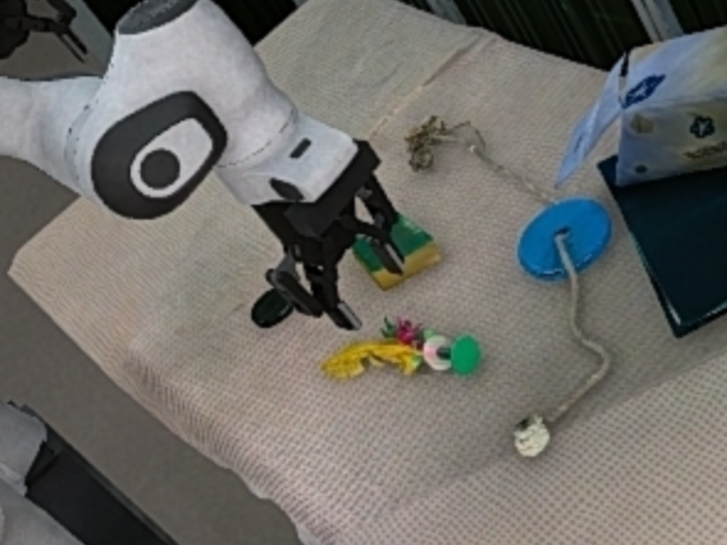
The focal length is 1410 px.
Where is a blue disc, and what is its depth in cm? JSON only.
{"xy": [580, 242], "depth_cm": 144.1}
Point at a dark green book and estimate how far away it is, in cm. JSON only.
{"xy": [671, 225], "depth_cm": 139.7}
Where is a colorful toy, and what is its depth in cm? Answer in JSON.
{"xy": [405, 348], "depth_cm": 144.9}
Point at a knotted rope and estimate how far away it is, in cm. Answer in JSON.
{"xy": [528, 445], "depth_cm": 127.6}
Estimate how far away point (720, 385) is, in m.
1.24
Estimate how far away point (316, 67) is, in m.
1.99
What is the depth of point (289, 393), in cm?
151.1
